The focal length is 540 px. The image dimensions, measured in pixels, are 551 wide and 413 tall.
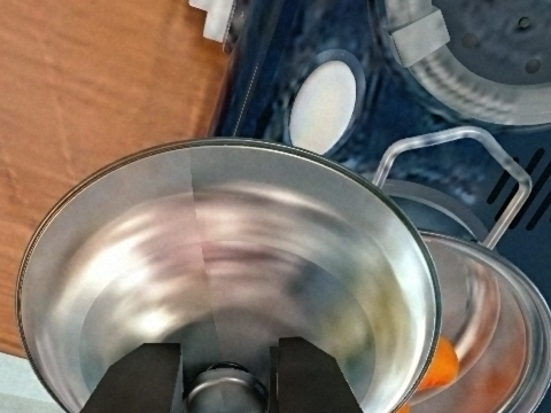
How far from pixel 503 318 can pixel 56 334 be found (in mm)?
128

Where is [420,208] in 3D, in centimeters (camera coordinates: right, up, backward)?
(4.0, -0.1, -14.9)

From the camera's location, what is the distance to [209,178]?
3.82 inches

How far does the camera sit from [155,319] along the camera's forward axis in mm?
103

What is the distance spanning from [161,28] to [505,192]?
125mm

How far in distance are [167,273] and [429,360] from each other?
66 millimetres

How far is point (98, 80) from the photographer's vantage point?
0.192 m

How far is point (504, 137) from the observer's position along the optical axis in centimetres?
16.1

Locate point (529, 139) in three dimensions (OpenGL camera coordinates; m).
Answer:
(0.075, 0.020, -0.161)

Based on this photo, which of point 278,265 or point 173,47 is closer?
point 278,265

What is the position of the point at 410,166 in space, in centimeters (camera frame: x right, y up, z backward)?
(4.1, 1.2, -16.5)

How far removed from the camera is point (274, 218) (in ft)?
0.322

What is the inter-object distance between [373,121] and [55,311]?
101 millimetres

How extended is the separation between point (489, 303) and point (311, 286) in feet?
0.305

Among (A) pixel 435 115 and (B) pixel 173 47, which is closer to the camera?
(A) pixel 435 115

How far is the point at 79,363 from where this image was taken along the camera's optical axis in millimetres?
111

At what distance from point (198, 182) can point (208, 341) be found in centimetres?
3.2

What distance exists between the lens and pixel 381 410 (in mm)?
123

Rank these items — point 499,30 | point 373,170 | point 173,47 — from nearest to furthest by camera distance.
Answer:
point 499,30 < point 373,170 < point 173,47

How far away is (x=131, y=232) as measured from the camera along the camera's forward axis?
0.323 ft

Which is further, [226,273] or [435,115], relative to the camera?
[435,115]

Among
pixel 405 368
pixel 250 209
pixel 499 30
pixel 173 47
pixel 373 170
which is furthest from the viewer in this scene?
pixel 173 47

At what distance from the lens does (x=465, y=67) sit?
149 mm
